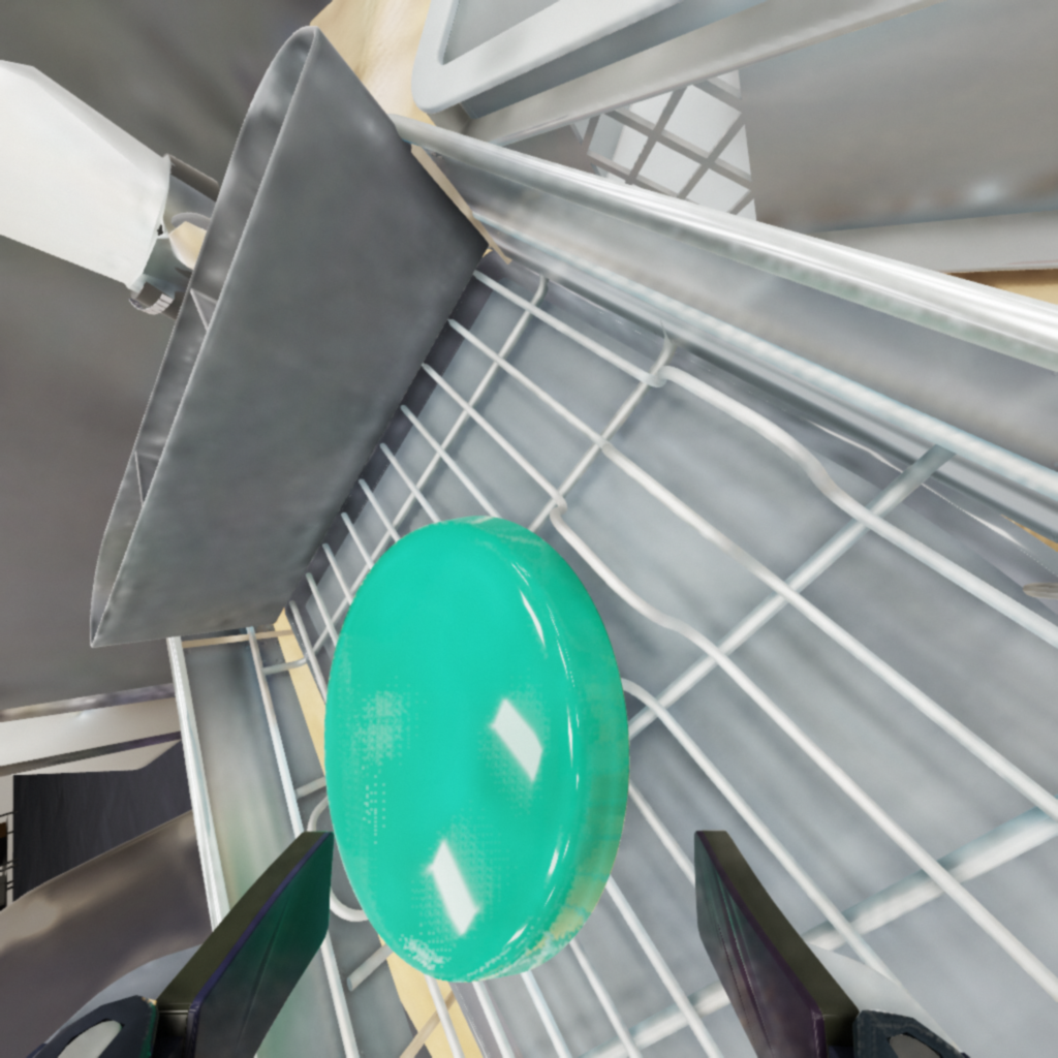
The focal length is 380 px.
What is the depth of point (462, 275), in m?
0.203
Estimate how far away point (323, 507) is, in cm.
24.6
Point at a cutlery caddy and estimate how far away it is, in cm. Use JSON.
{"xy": [254, 381], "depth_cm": 17.6}
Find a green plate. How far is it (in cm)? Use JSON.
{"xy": [479, 882], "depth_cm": 12.4}
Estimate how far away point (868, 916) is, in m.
0.105
